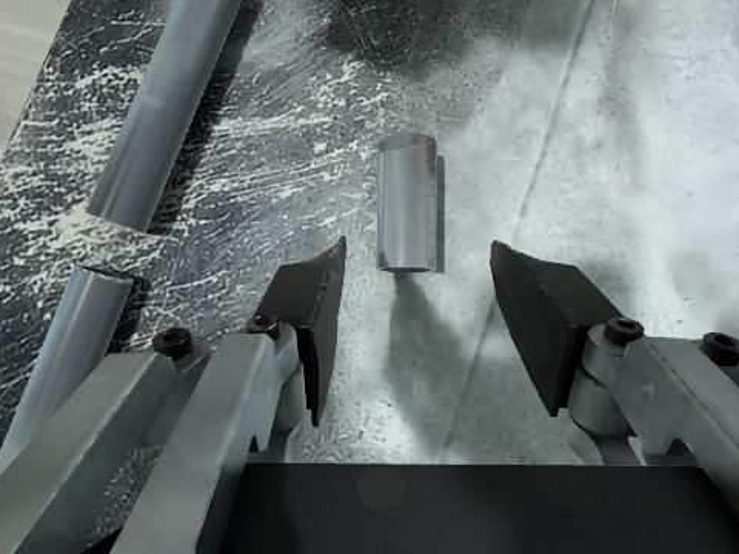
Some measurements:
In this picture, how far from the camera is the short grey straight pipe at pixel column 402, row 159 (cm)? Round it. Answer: 16 cm
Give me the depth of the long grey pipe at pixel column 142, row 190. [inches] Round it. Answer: 7 in
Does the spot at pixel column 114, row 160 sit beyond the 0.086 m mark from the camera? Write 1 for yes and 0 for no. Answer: 1
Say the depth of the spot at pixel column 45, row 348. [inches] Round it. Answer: 7 in
